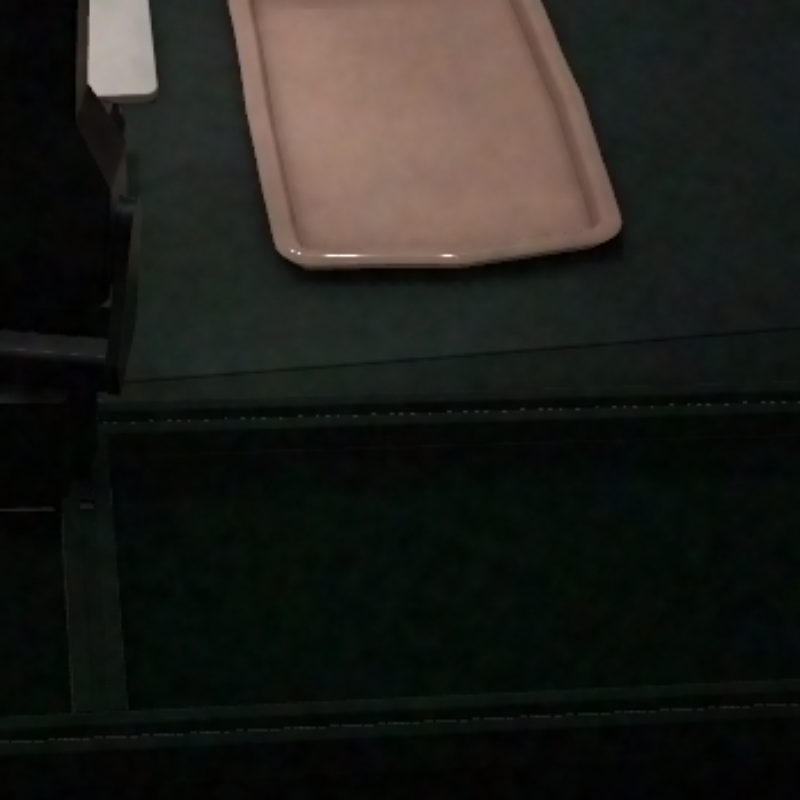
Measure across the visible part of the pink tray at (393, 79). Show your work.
Real span ≈ 15.5 cm
Edge pixels: (252, 135), (577, 86)
Span in pixels = √((577 - 252)² + (135 - 86)²) = 329 px
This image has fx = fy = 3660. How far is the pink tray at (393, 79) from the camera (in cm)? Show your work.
Distance = focal length × real span / span in pixels = 3660 × 15.5 / 329 = 172.4 cm
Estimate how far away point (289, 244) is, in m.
1.59
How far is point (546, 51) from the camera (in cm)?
171.5
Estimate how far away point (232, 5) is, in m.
1.73
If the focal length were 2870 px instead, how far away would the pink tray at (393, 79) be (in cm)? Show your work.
Distance = focal length × real span / span in pixels = 2870 × 15.5 / 329 = 135.2 cm
